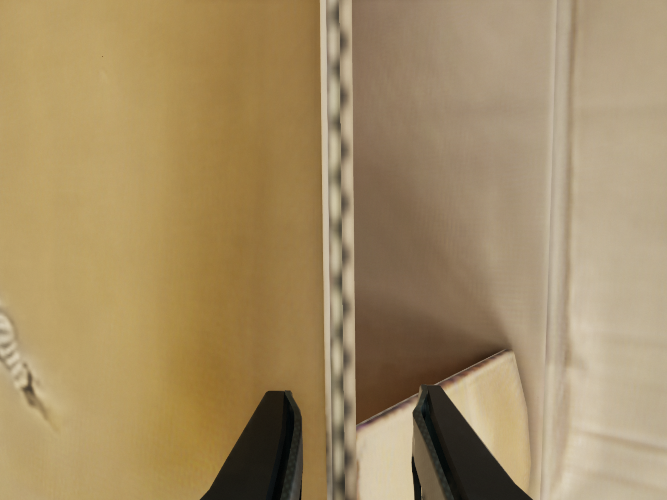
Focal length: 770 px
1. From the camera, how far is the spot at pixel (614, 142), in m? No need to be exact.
0.24
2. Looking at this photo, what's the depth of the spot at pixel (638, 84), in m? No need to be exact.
0.23
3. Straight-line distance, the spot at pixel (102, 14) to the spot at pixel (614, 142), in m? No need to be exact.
0.15
